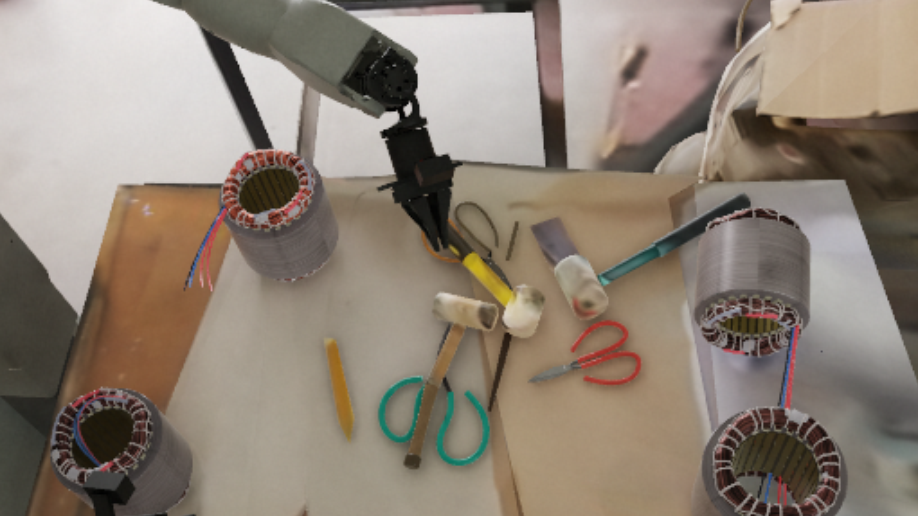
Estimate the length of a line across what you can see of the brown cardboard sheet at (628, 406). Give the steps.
True span ≈ 27.1 cm
Endpoints: (502, 424), (705, 396)
Span in the image = √((705 − 502)² + (424 − 396)²) = 205 px
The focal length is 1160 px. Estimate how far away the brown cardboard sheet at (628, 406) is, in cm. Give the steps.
Distance from the camera = focal length × true span ÷ span in the image = 1160 × 27.1 ÷ 205 = 153.3 cm
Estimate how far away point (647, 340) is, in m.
1.58
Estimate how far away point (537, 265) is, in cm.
165.0
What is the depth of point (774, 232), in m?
1.47
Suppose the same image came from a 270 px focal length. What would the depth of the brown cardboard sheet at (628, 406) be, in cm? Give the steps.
Distance from the camera = focal length × true span ÷ span in the image = 270 × 27.1 ÷ 205 = 35.7 cm
